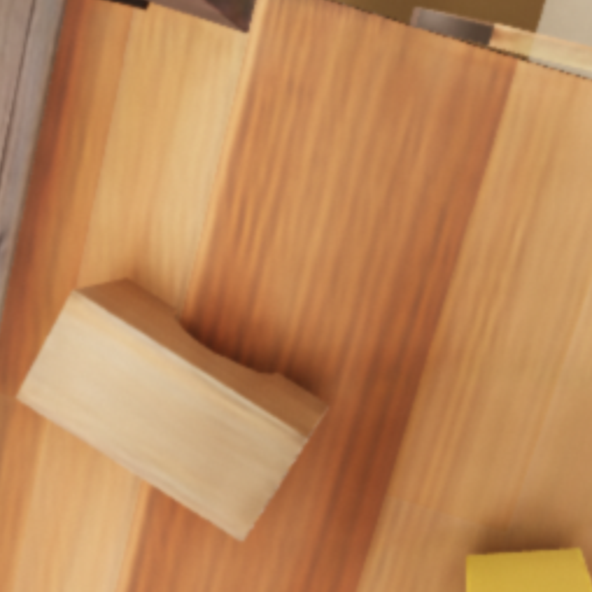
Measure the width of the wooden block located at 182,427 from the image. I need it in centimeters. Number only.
3.2
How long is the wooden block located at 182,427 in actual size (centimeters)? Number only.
6.0
